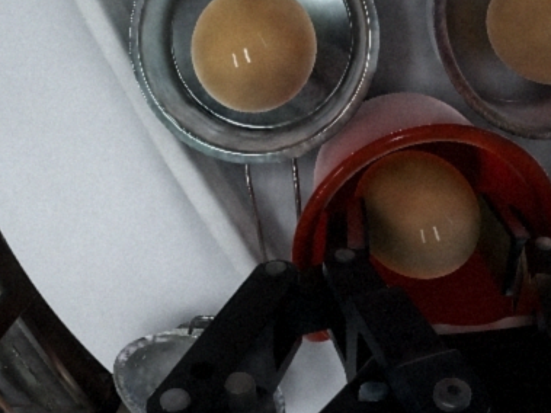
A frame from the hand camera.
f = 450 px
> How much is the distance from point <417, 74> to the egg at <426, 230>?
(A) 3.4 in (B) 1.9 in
(A) 3.4 in
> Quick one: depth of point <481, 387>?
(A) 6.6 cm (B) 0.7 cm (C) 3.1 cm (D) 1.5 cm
(A) 6.6 cm
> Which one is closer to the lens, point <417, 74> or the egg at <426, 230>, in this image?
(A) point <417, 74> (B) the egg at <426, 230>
(B) the egg at <426, 230>
